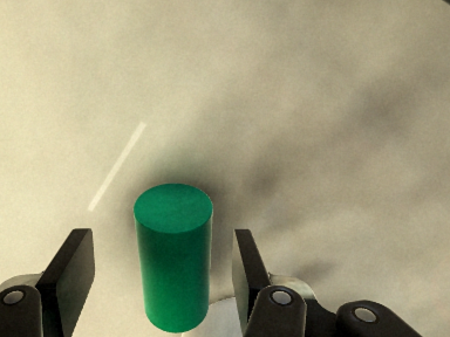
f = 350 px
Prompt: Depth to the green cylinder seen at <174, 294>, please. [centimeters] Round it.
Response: about 14 cm

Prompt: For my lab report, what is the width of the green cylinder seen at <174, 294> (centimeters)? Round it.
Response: about 3 cm

